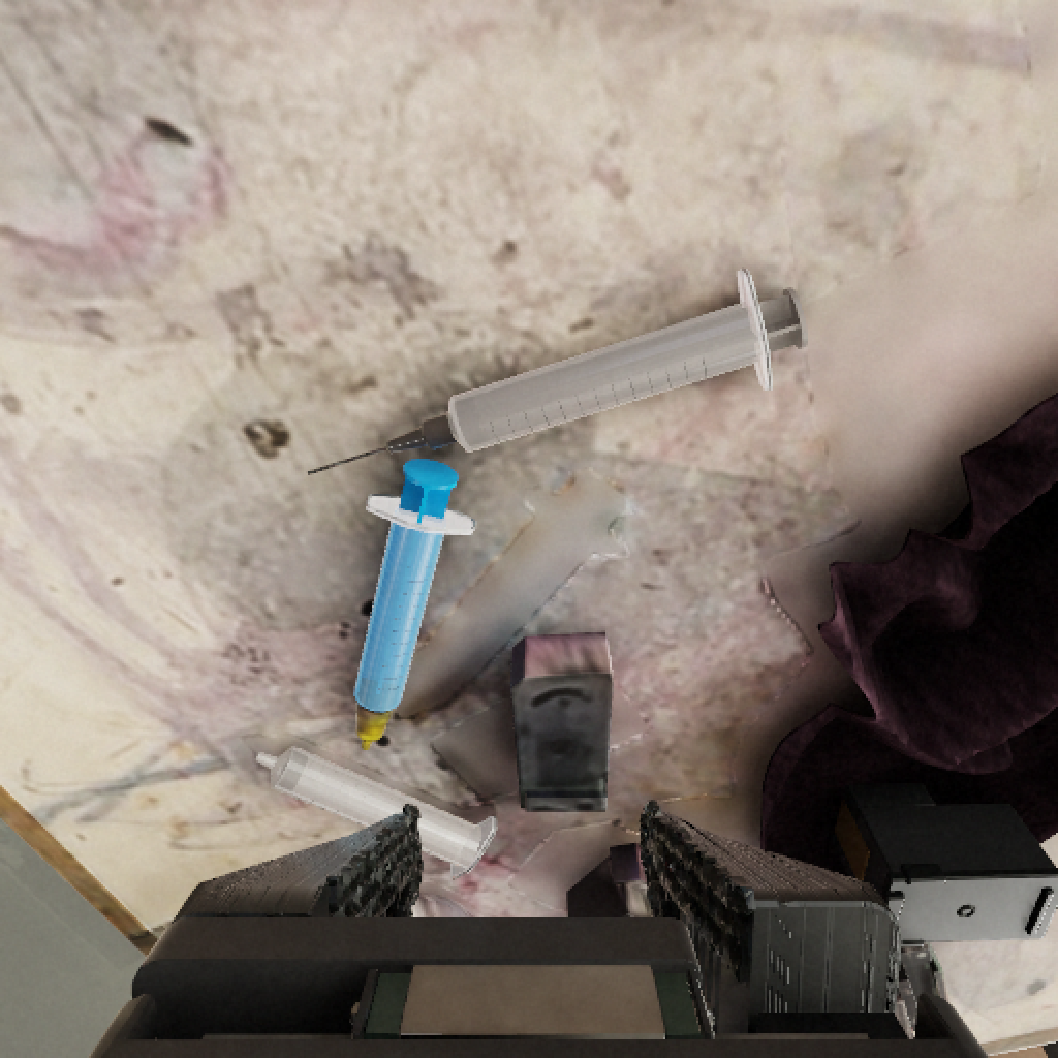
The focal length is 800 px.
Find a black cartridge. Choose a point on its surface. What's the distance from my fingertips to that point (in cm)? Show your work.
Where the fingertips would meet: pixel (532, 835), depth: about 18.6 cm
Black cartridge: pixel (556, 778), depth: about 25.2 cm
Ahead = object depth - fingertip depth = 25.2 - 18.6 = 6.6 cm
Right of the fingertips: about 0.8 cm
Down from the fingertips: about 0.7 cm
Straight-line distance = sqrt(ahead^2 + right^2 + down^2) = sqrt(6.6^2 + 0.8^2 + 0.7^2) = 6.7 cm
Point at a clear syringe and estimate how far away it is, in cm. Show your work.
Position in the image: (734, 341)
Edge pixels: (502, 442), (801, 308)
Span in the image = sqrt((801 - 502)^2 + (442 - 308)^2) = 328 px
True span: about 7.9 cm
Depth = focal length * true span / span in the image = 800 * 7.9 / 328 = 19.3 cm
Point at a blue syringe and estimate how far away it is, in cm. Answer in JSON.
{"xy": [379, 676], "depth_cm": 23.9}
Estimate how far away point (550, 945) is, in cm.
10.1
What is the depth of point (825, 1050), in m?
0.086
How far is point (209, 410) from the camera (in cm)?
21.4
